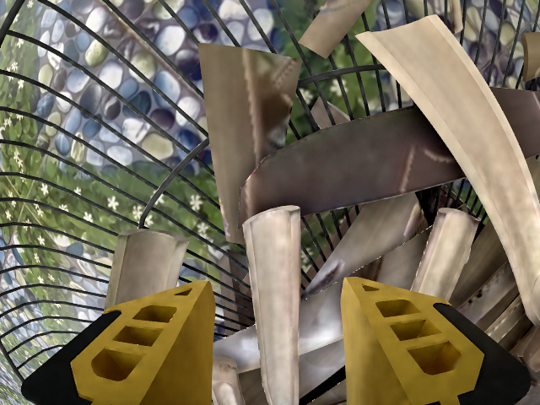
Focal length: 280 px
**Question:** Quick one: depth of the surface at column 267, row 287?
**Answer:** 10.6 centimetres.

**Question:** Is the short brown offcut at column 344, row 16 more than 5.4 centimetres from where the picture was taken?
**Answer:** Yep.

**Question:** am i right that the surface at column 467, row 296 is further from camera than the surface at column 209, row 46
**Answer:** Yep.

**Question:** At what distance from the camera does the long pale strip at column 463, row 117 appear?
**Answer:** 7.9 centimetres.

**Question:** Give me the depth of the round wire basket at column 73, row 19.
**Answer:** 6.3 centimetres.

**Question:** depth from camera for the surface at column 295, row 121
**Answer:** 36.0 centimetres.

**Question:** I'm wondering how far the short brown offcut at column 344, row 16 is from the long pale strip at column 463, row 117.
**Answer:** 5.6 centimetres.

